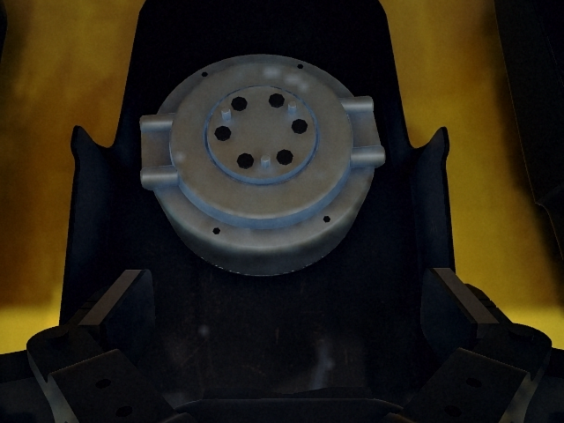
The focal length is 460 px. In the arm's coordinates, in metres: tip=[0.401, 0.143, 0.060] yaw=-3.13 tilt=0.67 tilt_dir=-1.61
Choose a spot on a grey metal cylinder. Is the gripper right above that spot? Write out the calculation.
Grey metal cylinder: pixel (212, 152)
Where the gripper would land: (282, 317)
Error right in the picture ≈ -0.028 m
Error up in the picture ≈ 0.053 m
Picture right, in the arm's axes = (cos(yaw), sin(yaw)) = (cos(-3.13), sin(-3.13)) = (-1.000, -0.012)
Picture up, in the arm's axes = (-sin(yaw), cos(yaw)) = (0.012, -1.000)
Move = error right × picture right + error up × picture up = -0.028 × (-1.000, -0.012) + 0.053 × (0.012, -1.000) = (0.029, -0.053) m
Goal = tip + move = (0.401, 0.143) + (0.029, -0.053) = (0.430, 0.090) m
Distance to move = √(0.029² + (-0.053)²) = 0.060 m
Lined up (within 0.02 m)? 0.060 ≥ 0.02, so no
